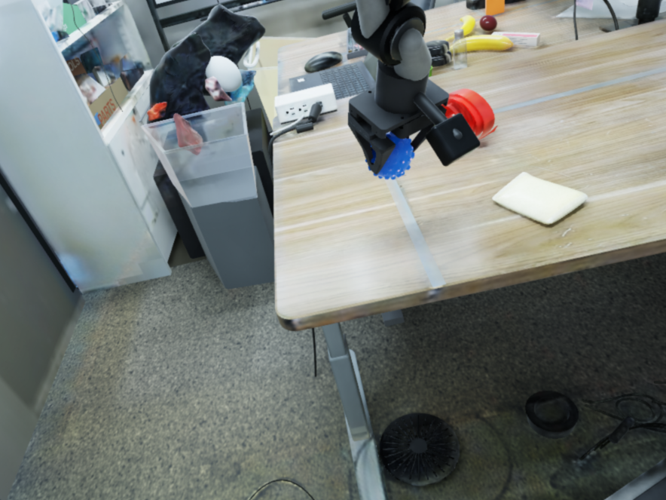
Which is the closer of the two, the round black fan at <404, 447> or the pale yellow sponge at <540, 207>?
the pale yellow sponge

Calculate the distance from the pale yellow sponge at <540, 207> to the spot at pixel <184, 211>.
1.80 meters

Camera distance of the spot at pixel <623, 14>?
1.42 meters

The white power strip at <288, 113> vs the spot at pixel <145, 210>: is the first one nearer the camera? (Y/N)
Y

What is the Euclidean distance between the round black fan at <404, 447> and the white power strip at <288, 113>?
0.95 meters

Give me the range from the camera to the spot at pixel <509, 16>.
1.62 meters

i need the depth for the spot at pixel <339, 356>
1.25 meters

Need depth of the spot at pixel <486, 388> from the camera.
1.56 meters

